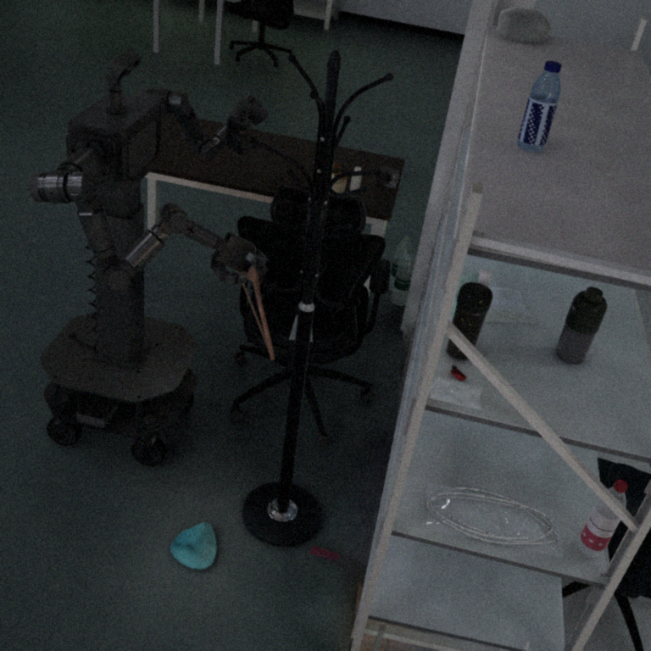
| straight-line distance point (153, 331) to the white cord coil at (523, 518) | 1.73 meters |
| point (252, 511)–the light brown clothes hanger at (251, 275) distance | 1.08 meters |
| the light brown clothes hanger at (251, 275) depth value | 2.31 meters |
| closer to camera (point (252, 511) vs the blue drink bottle at (541, 99)) | The blue drink bottle at (541, 99) |
| point (43, 609) distance from the dark bottle at (583, 309) | 1.95 meters |
| point (234, 521) / the blue drink bottle at (541, 99) distance | 1.88 meters |
